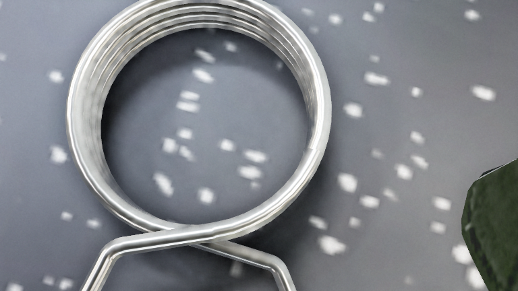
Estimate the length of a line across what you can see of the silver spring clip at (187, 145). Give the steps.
Physical size ≈ 5.5 cm
Opposite edges: (68, 145), (326, 145)
Size in pixels = 326 - 68 = 258 px
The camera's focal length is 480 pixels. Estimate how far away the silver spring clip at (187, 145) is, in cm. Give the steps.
Depth = focal length × physical size / size in pixels = 480 × 5.5 / 258 = 10.2 cm
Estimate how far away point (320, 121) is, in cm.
10.2
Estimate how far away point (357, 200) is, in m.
0.118
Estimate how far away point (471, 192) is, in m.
0.080
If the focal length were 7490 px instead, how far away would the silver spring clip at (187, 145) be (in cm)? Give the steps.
Depth = focal length × physical size / size in pixels = 7490 × 5.5 / 258 = 159.7 cm
